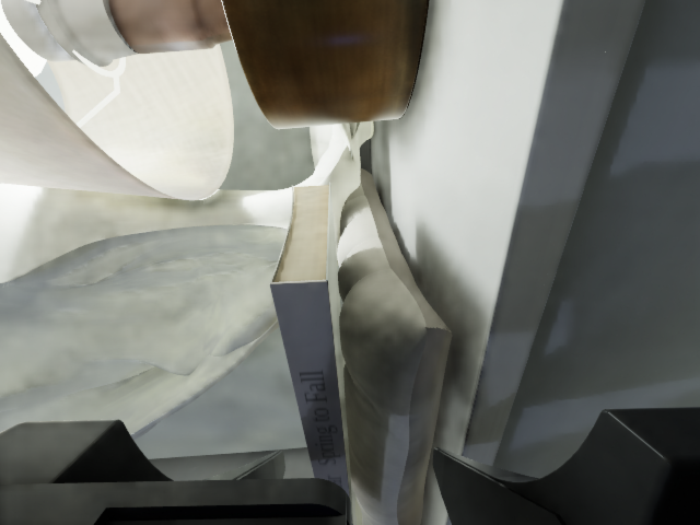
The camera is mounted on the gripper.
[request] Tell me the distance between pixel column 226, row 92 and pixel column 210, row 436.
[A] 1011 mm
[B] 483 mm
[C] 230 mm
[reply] [A] 1011 mm
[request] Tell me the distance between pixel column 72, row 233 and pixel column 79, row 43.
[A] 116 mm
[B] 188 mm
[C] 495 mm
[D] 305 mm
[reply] [B] 188 mm
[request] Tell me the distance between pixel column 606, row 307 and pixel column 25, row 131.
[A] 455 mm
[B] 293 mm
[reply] [B] 293 mm
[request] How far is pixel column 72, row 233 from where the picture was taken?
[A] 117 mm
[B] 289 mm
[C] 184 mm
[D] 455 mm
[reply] [B] 289 mm
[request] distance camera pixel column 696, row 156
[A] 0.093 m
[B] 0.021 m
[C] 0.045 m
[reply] [A] 0.093 m
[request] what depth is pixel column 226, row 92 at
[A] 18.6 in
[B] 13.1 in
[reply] [B] 13.1 in
